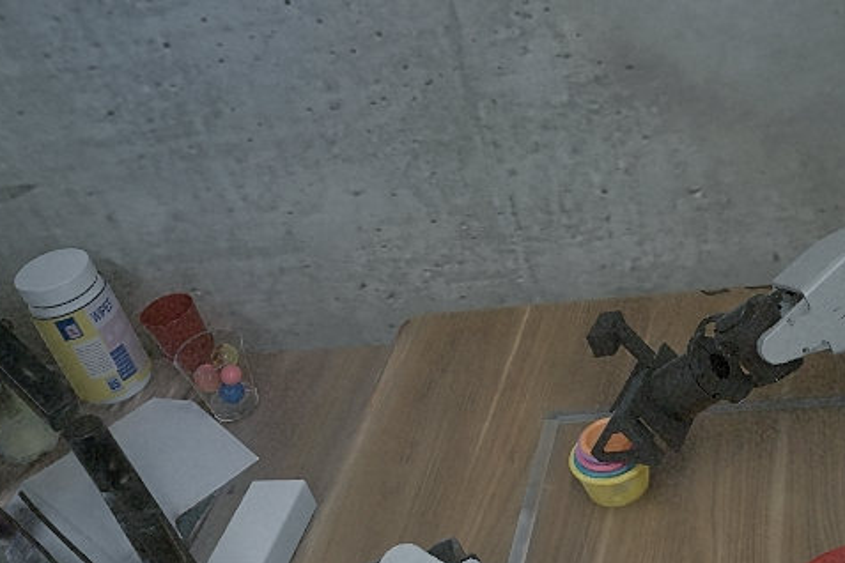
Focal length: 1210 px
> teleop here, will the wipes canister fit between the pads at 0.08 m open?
no
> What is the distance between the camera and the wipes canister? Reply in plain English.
Maybe 1.65 m.
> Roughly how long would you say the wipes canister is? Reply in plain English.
It's 0.23 m long.
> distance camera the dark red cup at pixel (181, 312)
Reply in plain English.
Around 1.71 m.
